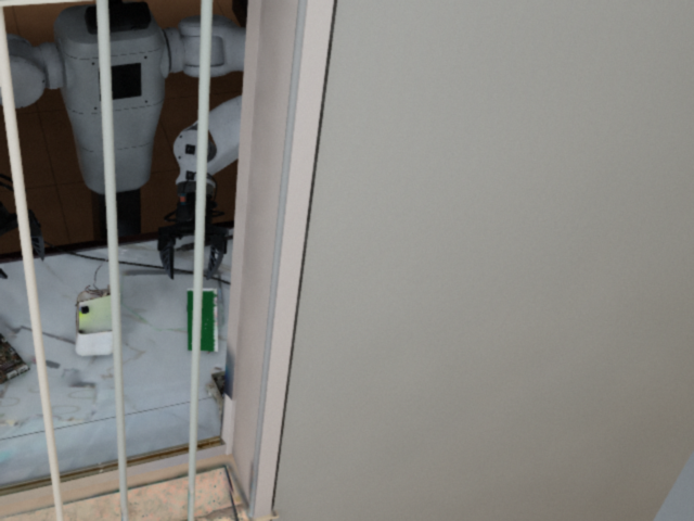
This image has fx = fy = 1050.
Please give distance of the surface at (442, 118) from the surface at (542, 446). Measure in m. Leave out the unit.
0.92
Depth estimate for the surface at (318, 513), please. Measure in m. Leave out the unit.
1.91
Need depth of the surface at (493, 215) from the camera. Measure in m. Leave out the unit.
1.51
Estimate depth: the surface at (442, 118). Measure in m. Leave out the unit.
1.34
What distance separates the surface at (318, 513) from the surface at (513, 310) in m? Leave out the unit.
0.55
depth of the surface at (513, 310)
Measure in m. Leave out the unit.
1.69
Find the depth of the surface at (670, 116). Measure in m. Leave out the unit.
1.49
